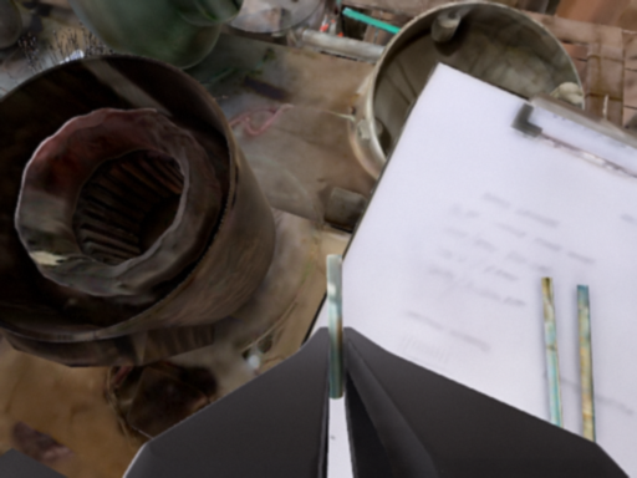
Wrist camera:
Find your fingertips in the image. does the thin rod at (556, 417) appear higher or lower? lower
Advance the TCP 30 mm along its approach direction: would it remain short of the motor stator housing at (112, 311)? yes
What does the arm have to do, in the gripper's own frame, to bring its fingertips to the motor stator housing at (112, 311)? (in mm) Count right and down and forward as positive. (-129, 29, 76)
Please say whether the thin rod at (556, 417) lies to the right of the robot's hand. yes
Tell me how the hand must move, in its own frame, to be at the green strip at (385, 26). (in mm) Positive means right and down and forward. (79, -218, 363)
